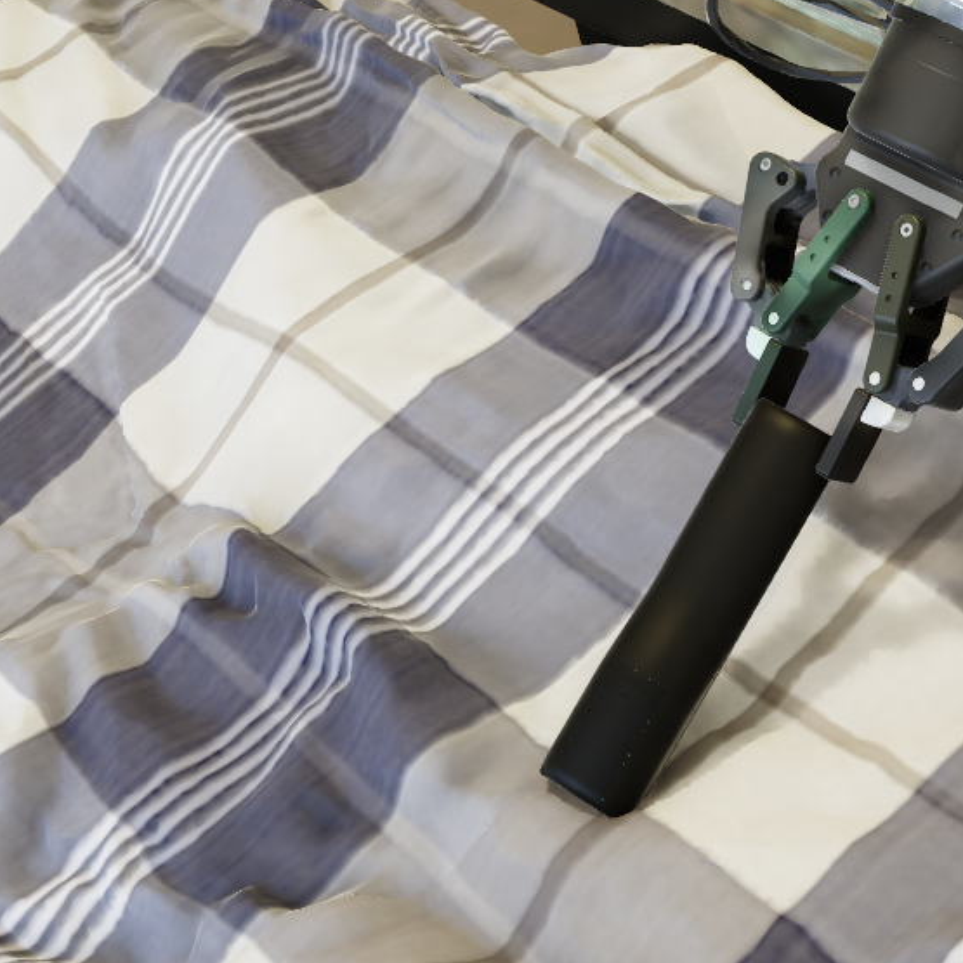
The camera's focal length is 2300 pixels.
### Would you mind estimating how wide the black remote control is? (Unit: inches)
Maybe 1.6 inches.

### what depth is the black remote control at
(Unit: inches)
Depth: 34.9 inches.

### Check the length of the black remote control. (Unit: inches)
6.7 inches or so.

